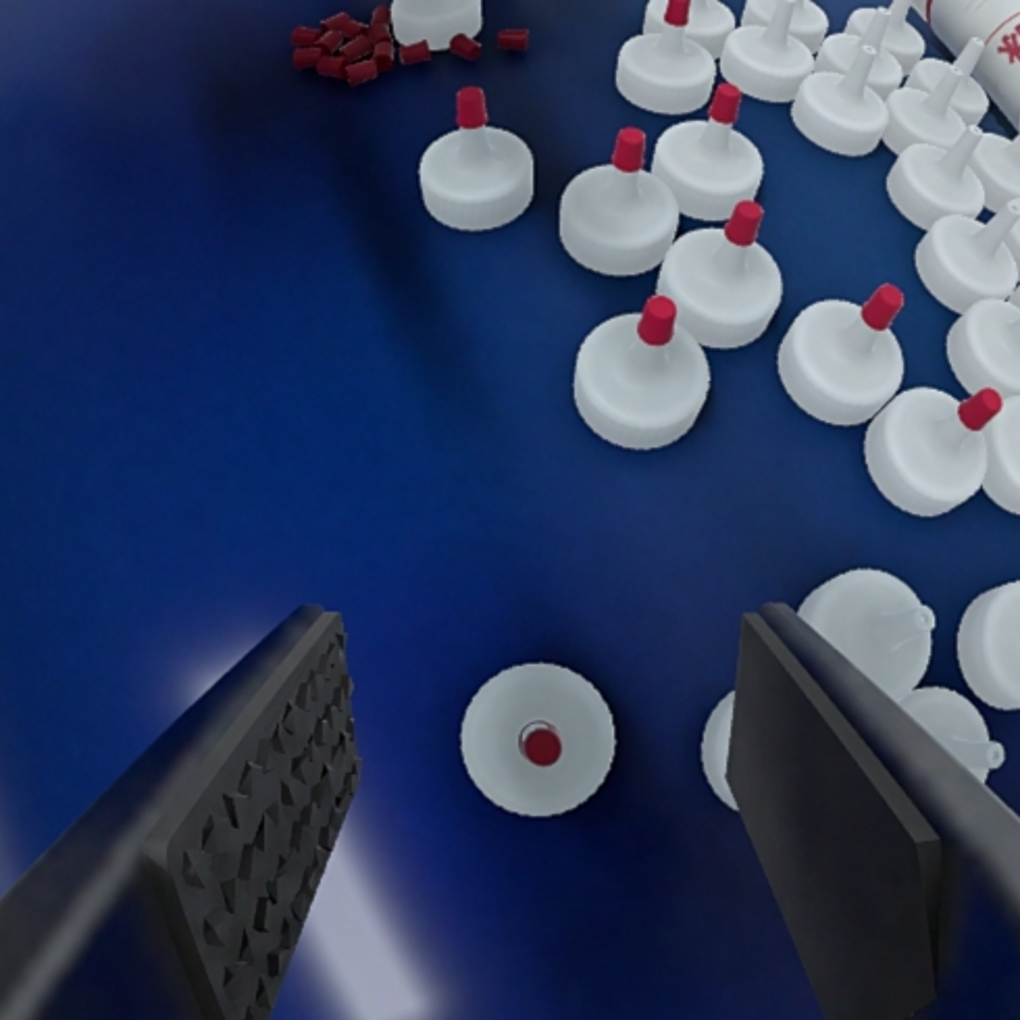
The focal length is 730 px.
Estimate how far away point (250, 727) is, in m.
0.058
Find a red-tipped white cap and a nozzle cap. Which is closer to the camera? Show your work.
Red-tipped white cap: pixel (912, 425), depth: about 16.9 cm
Nozzle cap: pixel (498, 773), depth: about 14.9 cm
Comparison: 14.9 < 16.9
Closer: nozzle cap
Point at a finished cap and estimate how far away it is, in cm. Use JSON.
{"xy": [615, 211], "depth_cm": 17.6}
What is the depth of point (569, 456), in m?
0.179
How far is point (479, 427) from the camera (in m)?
0.180
